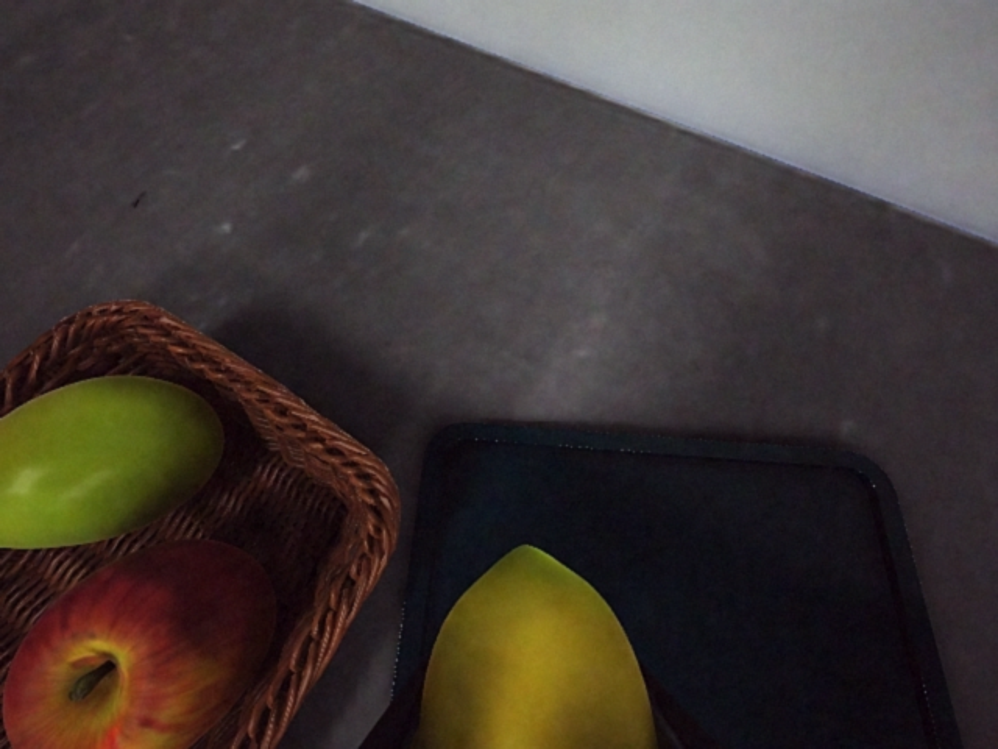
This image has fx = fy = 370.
To grasp the green fruit located at column 116, row 472, the jaws have to slide left.
Ignoring sideways offset, the green fruit located at column 116, row 472 is ahead of the fingertips along the gripper's pointing direction by forty-five millimetres.
According to the wrist camera, the green fruit located at column 116, row 472 sits relative to the claw's center line at forty-four millimetres up.
